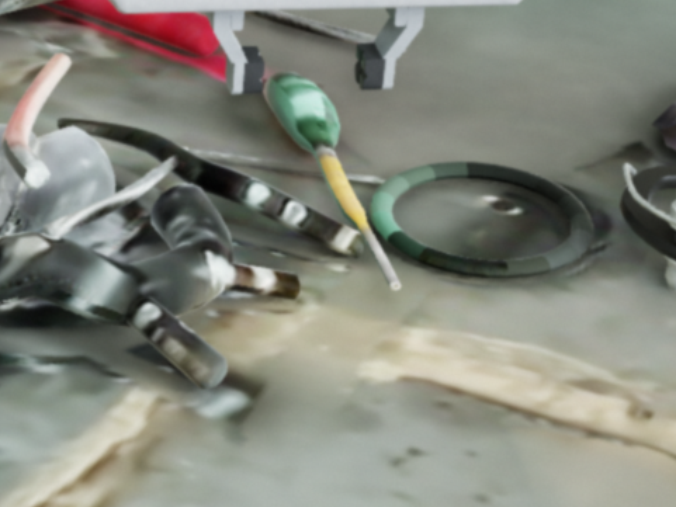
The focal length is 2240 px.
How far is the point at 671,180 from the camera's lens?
1007 mm

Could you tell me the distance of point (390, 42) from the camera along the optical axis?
1.045 metres

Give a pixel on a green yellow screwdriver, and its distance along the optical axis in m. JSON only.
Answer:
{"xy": [316, 135], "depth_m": 1.028}

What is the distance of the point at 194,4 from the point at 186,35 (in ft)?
0.409

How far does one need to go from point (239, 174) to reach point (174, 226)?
49 mm

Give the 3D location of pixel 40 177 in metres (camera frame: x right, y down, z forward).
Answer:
(-0.120, -0.031, 0.903)

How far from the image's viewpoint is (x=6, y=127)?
0.946 metres

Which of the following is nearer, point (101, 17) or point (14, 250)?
point (14, 250)

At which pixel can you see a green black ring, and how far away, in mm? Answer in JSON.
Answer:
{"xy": [392, 188], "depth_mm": 1010}

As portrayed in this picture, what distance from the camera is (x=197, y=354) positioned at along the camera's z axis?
0.855 meters

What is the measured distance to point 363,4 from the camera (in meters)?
1.019

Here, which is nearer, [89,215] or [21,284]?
[21,284]

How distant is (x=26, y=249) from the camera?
33.36 inches

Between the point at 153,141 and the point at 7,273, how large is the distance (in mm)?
161

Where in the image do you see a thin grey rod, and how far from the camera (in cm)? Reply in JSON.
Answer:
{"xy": [290, 21], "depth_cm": 116.5}

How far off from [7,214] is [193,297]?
0.314 feet

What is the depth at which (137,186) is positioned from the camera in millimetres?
928

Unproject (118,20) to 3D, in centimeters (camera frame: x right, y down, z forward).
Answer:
(-11.2, -11.9, 114.4)

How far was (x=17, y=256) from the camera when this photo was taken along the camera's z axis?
2.772 ft

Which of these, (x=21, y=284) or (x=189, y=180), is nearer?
(x=21, y=284)
